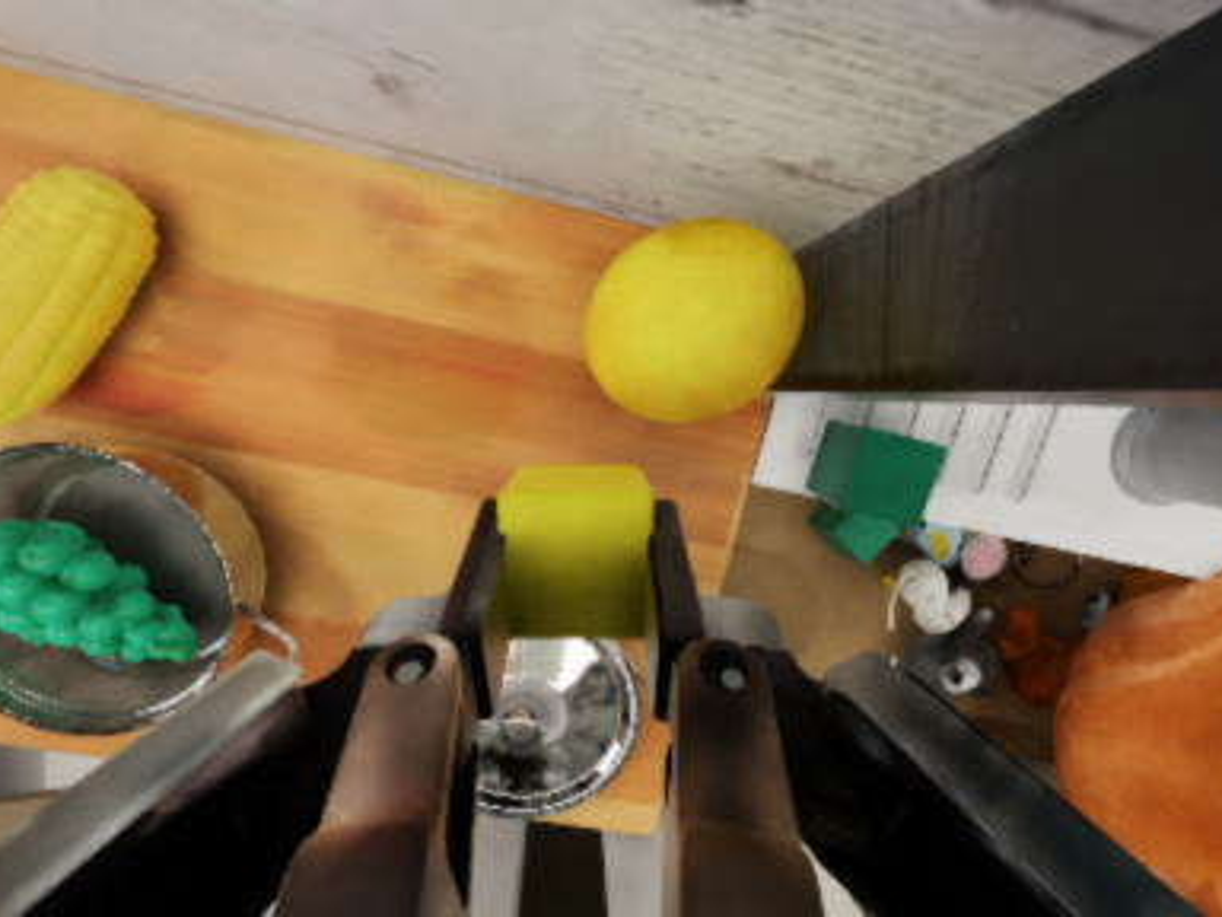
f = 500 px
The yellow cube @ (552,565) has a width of 1in.
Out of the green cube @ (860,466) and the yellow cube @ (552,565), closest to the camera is the yellow cube.
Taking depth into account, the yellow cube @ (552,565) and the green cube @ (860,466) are 5in apart.
